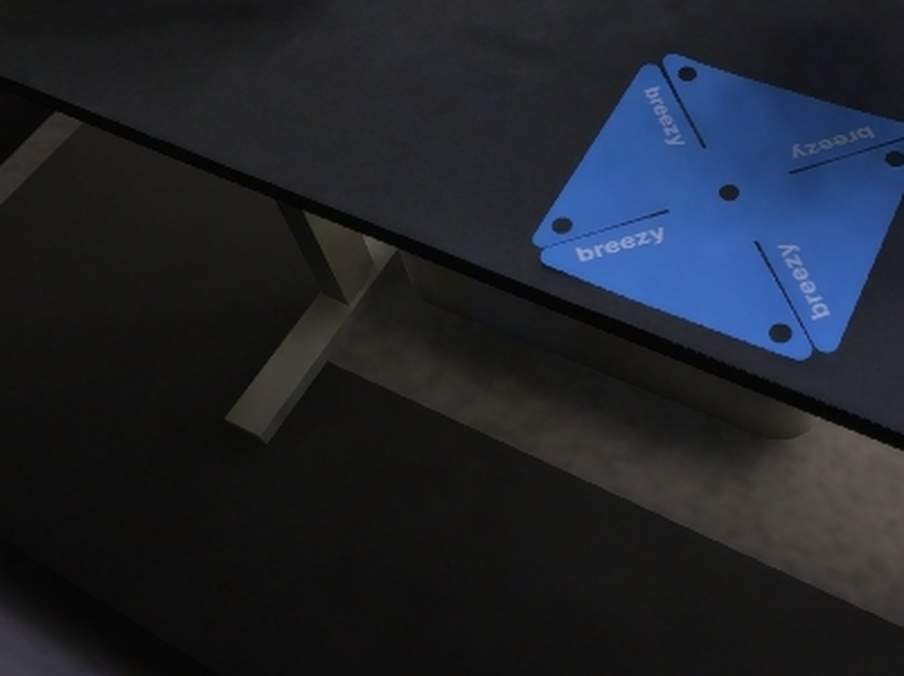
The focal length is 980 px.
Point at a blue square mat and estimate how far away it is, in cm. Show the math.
Position in the image: (654, 267)
Opposite edges: (590, 144), (876, 252)
Apparent size = sqrt((876 - 590)**2 + (252 - 144)**2) = 306 px
Physical size ~ 20.9 cm
Distance = focal length * physical size / apparent size = 980 * 20.9 / 306 = 66.9 cm
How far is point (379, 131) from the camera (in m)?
0.72
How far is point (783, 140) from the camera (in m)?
0.68
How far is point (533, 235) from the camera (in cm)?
65.8
